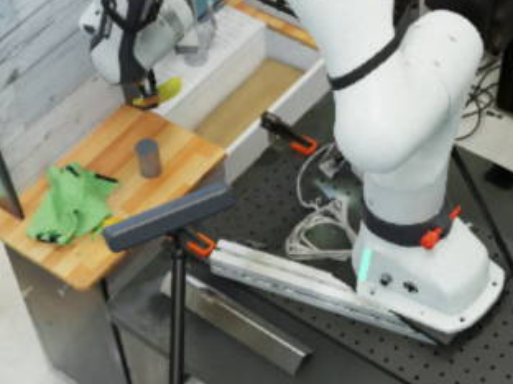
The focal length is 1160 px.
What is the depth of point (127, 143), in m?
2.176
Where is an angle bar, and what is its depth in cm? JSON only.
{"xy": [273, 345], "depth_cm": 168.6}
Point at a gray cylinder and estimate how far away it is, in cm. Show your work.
Position in the image: (153, 166)
Edges: (145, 139), (151, 178)
Size in pixels = sqrt((151 - 145)^2 + (178 - 139)^2) = 39 px
Real size ≈ 7.2 cm
Distance from the camera = focal length * real size / size in pixels = 1160 * 7.2 / 39 = 214.2 cm
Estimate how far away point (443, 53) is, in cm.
141.3
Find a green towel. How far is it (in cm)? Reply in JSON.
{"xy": [87, 196], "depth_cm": 205.7}
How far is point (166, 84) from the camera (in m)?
2.071
